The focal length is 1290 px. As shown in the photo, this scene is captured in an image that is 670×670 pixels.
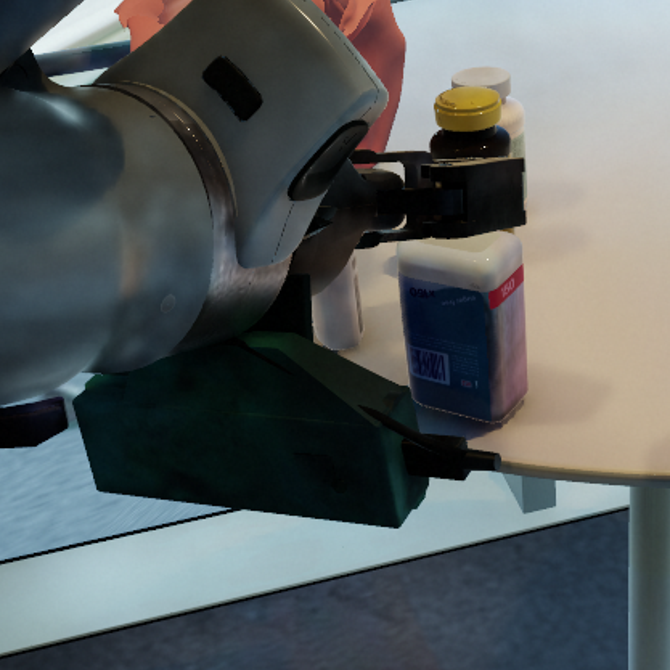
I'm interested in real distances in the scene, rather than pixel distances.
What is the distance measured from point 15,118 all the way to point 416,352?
353 millimetres

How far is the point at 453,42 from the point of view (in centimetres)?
120.9

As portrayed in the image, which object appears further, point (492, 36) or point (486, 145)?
point (492, 36)

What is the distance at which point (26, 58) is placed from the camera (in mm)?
386

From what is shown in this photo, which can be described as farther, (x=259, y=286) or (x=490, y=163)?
(x=490, y=163)

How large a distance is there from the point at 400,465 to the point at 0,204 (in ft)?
0.545

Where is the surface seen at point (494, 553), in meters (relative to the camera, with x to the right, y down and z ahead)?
(0.264, 0.362, 2.153)

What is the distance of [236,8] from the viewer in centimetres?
39.0

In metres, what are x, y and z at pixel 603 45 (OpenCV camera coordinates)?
(0.244, -0.263, 1.157)

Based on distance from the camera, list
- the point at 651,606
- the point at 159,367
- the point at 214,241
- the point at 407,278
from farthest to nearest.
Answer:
the point at 651,606
the point at 407,278
the point at 159,367
the point at 214,241

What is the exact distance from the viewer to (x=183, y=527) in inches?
90.25

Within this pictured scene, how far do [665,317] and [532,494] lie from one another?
1.497 metres

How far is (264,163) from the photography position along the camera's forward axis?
1.265ft

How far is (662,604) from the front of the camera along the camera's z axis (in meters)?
1.198

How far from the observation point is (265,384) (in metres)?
0.432

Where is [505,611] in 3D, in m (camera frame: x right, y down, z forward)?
(0.267, 0.433, 2.036)

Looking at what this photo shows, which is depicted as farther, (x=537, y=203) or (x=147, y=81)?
(x=537, y=203)

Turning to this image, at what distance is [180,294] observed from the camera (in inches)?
14.85

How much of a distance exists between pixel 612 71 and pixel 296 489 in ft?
2.486

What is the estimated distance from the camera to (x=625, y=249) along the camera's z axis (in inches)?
31.79

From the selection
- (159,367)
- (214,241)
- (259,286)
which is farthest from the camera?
(159,367)

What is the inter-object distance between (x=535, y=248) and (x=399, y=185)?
35.6cm

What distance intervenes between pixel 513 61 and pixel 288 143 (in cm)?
80.2
